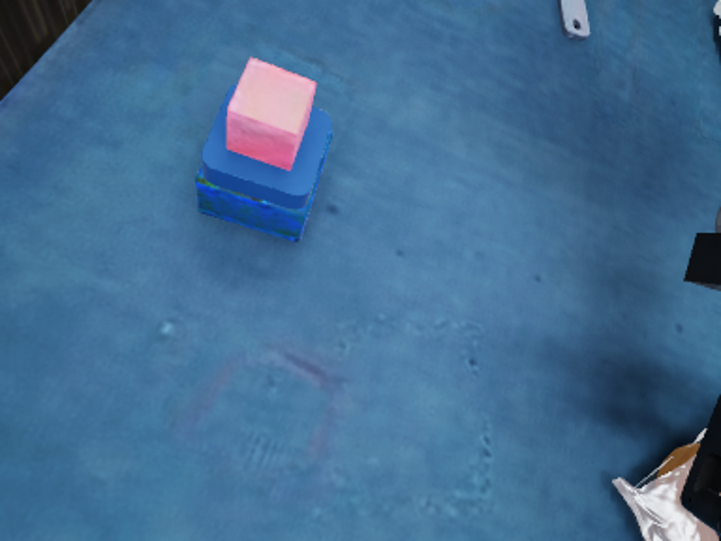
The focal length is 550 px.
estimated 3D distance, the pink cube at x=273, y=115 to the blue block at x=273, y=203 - 0.057 metres
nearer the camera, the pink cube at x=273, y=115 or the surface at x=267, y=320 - the pink cube at x=273, y=115
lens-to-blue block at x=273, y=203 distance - 0.318 metres
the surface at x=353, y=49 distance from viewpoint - 0.419 metres
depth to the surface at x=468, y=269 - 0.373 metres
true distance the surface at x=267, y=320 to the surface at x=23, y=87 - 0.204 metres
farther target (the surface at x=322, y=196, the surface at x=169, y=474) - the surface at x=322, y=196
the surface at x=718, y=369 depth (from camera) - 0.389 metres
